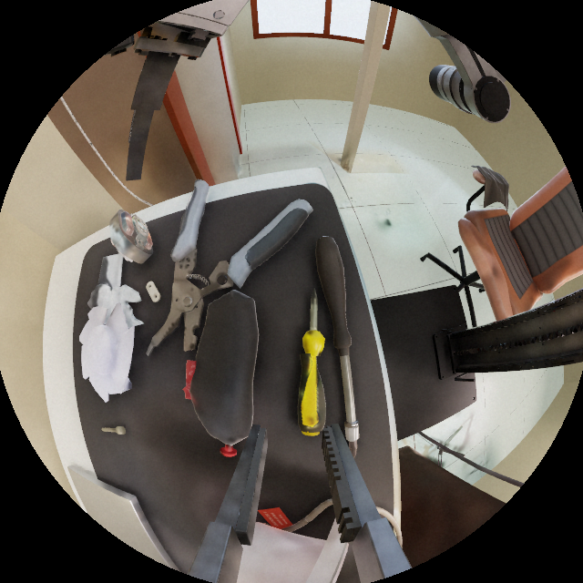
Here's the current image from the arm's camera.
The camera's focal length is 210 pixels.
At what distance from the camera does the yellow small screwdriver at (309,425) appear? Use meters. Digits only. 0.124
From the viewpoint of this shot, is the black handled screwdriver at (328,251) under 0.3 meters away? Yes.
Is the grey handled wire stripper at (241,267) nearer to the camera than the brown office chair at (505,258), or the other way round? grey handled wire stripper
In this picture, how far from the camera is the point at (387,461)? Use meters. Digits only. 0.126
